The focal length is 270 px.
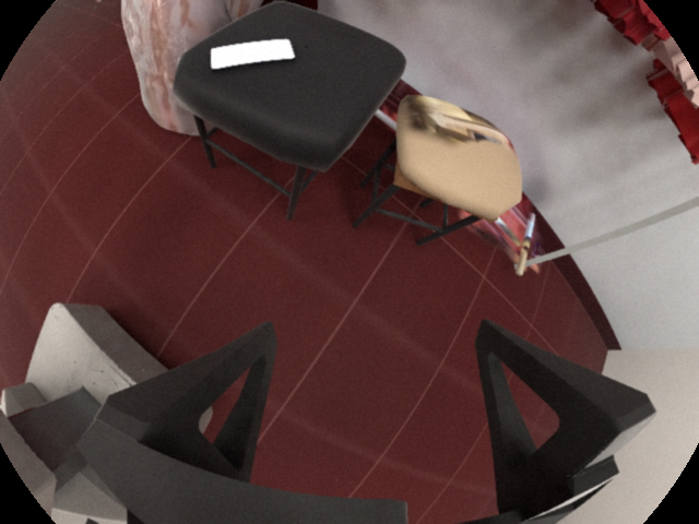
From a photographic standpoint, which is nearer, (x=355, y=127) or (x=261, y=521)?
(x=261, y=521)

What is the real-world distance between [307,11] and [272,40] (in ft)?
0.611

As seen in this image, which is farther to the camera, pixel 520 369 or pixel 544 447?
pixel 520 369

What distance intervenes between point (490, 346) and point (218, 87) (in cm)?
51.7

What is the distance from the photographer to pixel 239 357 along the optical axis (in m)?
0.080

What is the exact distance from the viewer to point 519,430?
2.86 inches

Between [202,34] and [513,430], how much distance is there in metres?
0.808

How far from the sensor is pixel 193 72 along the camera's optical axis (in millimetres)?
356

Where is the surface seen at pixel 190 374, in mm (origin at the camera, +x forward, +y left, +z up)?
(61, 43, -31)

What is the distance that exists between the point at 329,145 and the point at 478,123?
1.297 feet

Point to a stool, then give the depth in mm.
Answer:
(402, 182), 535 mm

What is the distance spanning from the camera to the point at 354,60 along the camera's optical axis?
1.482ft

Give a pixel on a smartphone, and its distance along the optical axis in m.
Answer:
(274, 47), 0.395 m

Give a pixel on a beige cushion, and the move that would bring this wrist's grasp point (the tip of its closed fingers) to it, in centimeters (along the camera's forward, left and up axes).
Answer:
(457, 165), offset (37.9, -20.3, 22.4)

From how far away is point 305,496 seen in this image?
0.100 ft

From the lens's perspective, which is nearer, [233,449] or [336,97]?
[233,449]

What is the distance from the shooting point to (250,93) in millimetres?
379

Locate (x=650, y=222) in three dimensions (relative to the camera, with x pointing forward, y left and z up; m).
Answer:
(0.454, -0.926, 0.123)

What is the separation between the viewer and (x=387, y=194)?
0.621 meters

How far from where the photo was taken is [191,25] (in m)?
0.377
